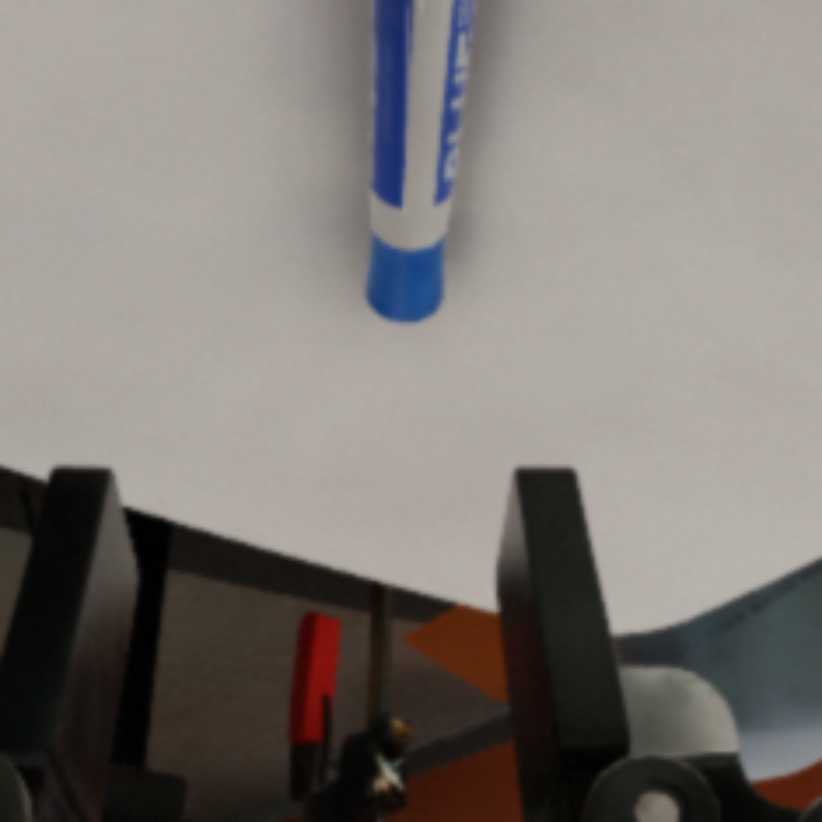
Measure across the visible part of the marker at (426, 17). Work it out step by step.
Real span ≈ 1.7 cm
Opposite edges: (371, 17), (471, 17)
Span in pixels = 471 - 371 = 100 px
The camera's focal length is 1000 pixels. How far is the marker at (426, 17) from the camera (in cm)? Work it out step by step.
Distance from the camera = focal length * real span / span in pixels = 1000 * 1.7 / 100 = 17.0 cm
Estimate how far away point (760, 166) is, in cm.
20.1
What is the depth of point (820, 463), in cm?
30.5
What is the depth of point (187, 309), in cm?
24.7
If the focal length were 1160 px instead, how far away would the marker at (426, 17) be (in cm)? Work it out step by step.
Distance from the camera = focal length * real span / span in pixels = 1160 * 1.7 / 100 = 19.7 cm
